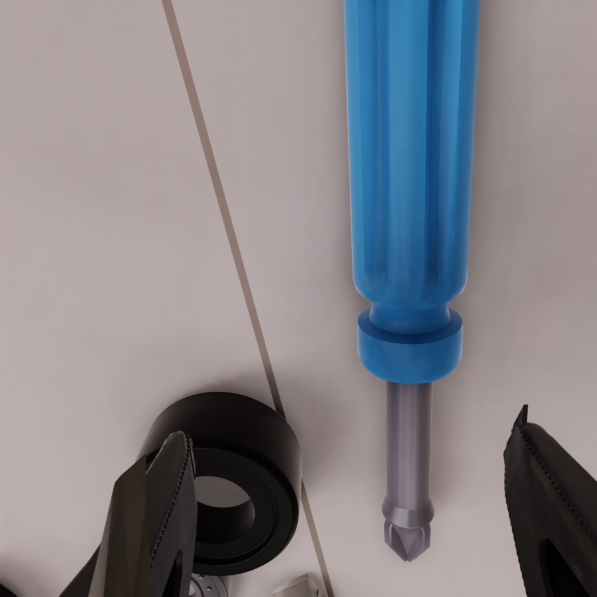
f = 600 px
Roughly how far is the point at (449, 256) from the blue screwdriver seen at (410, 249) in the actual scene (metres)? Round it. I'd say 0.01 m.
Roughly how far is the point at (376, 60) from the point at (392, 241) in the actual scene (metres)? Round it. I'd say 0.03 m.
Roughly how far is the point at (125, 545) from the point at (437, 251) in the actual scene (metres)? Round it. I'd say 0.11 m.
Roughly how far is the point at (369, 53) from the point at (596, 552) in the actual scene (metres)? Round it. I'd say 0.09 m.
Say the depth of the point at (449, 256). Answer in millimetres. Estimated at 123 mm.
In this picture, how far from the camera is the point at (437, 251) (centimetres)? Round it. That's 12 cm.
